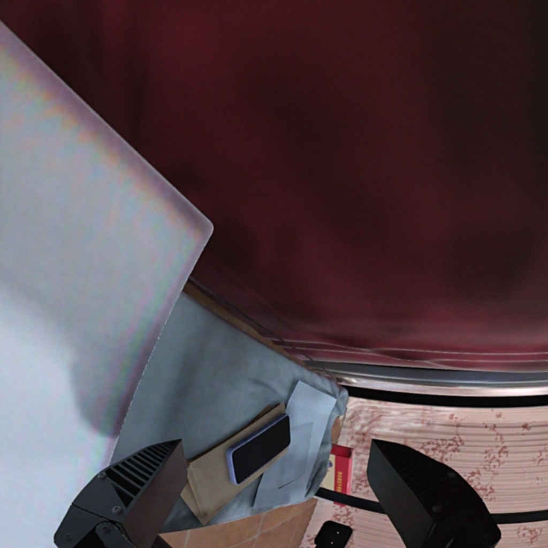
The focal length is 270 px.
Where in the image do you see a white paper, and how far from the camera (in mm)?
[318, 402], 583 mm

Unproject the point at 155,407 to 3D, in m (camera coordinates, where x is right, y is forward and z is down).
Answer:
(-0.142, 0.271, 0.160)

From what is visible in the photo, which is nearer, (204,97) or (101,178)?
(101,178)

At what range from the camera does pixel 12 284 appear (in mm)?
68

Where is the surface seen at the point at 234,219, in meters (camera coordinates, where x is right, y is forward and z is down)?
(-0.075, 0.501, -0.105)

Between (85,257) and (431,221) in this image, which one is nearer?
(85,257)

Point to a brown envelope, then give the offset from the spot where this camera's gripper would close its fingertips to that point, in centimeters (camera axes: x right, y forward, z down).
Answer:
[216, 480], offset (-8.9, 18.4, 21.9)

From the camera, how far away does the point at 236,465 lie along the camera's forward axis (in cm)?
33.8

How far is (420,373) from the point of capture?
3.510ft

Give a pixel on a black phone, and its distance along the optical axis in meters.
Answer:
(257, 453), 0.379 meters

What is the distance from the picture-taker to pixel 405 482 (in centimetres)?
7.2

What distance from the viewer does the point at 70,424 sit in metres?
0.09

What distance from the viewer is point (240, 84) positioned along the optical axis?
25.7cm

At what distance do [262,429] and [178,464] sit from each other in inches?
13.79

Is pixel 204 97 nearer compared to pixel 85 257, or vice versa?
pixel 85 257

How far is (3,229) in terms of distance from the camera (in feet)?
0.21

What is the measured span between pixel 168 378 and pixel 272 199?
1.015 feet

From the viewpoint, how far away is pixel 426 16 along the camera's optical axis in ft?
0.40

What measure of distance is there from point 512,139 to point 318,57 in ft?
0.73

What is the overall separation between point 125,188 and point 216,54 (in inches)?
9.30
